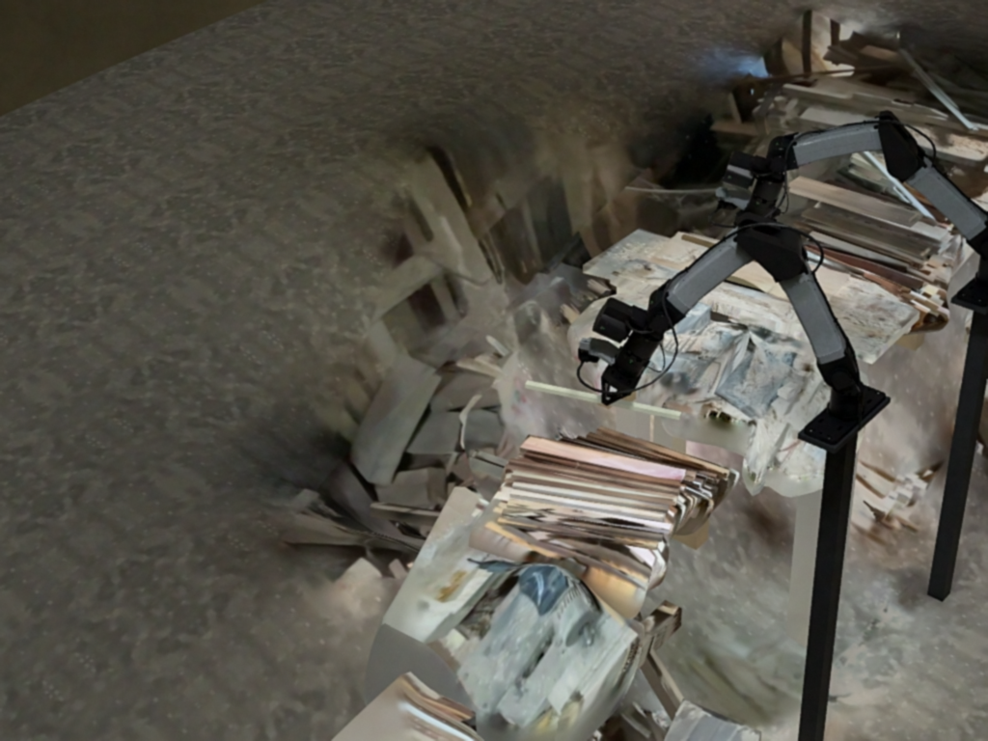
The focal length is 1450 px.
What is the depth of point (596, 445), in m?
3.097
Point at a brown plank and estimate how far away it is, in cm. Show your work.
Pixel: (925, 248)
Opposite edges: (803, 210), (929, 250)
Size in pixels = √((929 - 803)² + (250 - 210)²) = 132 px
True size ≈ 32.9 cm
Distance from the camera = focal length × true size / size in pixels = 1450 × 32.9 / 132 = 361.4 cm
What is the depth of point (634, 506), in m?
2.791
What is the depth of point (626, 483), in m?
2.838
